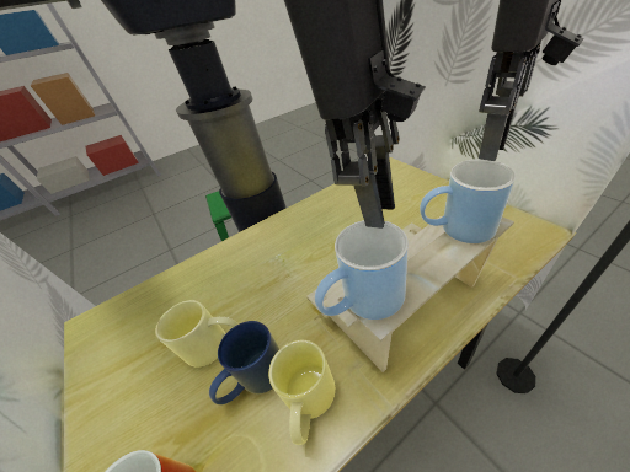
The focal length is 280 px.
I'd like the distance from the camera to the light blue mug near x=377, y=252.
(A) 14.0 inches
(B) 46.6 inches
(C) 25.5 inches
A
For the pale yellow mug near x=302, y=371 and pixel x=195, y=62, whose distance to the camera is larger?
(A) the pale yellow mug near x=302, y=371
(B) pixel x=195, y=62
B
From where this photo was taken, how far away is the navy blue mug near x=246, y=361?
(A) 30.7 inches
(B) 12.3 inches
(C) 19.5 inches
C
